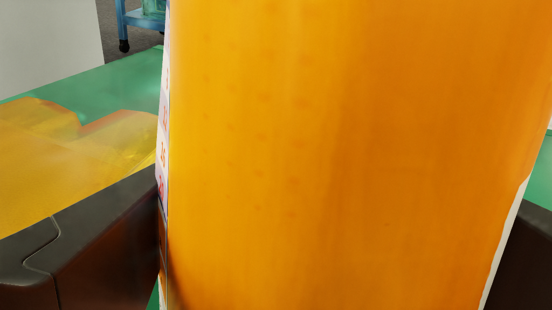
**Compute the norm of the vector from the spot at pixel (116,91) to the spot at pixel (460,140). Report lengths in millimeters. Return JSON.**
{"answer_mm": 615}

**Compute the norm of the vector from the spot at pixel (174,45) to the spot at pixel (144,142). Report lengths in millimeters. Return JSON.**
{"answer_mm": 456}

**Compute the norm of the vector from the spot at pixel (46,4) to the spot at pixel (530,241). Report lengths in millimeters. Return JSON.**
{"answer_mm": 1597}

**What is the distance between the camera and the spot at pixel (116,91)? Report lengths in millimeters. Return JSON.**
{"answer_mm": 621}

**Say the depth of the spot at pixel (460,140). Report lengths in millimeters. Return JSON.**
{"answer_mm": 55}

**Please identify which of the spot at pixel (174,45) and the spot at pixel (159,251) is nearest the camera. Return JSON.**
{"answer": "spot at pixel (174,45)"}

